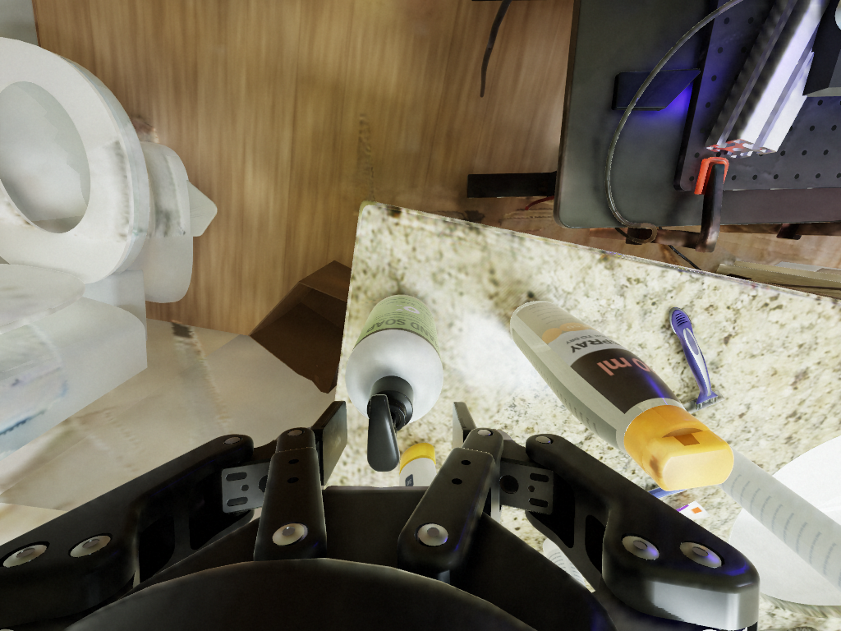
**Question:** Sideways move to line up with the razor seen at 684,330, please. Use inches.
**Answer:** right by 10.6

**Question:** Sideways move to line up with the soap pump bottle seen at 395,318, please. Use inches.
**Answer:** left by 0.3

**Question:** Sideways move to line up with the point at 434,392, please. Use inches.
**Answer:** right by 0.8

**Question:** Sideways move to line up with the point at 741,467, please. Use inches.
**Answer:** right by 12.4

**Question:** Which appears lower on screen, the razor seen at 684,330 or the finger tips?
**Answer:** the finger tips

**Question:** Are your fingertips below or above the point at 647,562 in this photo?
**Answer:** above

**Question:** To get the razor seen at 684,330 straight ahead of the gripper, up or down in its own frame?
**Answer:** up

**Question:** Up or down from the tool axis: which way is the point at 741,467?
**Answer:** down

